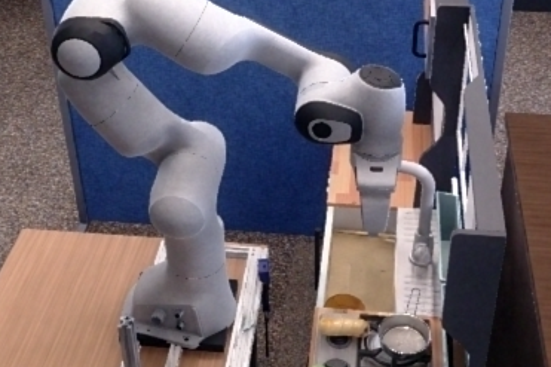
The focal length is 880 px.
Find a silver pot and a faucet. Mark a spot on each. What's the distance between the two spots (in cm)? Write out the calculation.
Silver pot: pixel (409, 339), depth: about 165.7 cm
Faucet: pixel (412, 168), depth: about 175.7 cm
Gap in the image plane: about 31.0 cm
Depth gap = 175.7 - 165.7 = 10.0 cm
Distance = sqrt(gap in the image plane^2 + depth gap^2) = sqrt(31.0^2 + 10.0^2) = 32.6 cm
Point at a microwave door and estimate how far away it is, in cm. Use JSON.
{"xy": [428, 39], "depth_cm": 181.7}
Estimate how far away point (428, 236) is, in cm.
180.1
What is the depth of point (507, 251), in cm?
204.1
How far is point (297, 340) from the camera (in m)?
2.370
